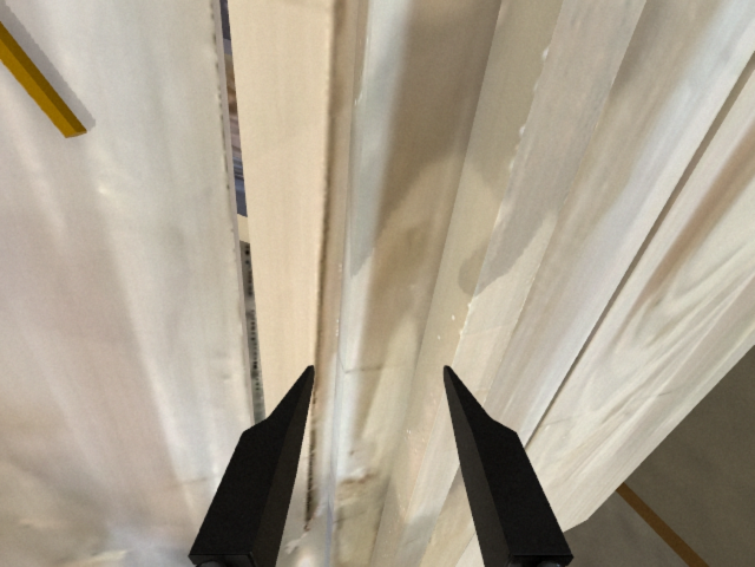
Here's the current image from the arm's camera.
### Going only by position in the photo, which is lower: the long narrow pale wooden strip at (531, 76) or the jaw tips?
The jaw tips are lower in the photo.

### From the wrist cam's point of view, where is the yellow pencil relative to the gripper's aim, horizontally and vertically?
Approximately 0.106 m to the left and 0.098 m up.

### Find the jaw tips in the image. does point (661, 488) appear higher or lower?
In the image, point (661, 488) appears lower than the jaw tips.

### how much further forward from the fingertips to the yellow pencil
Roughly 0.019 m ahead of the tips.

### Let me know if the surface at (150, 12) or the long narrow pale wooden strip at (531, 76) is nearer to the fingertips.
Pretty sure it's the long narrow pale wooden strip at (531, 76).

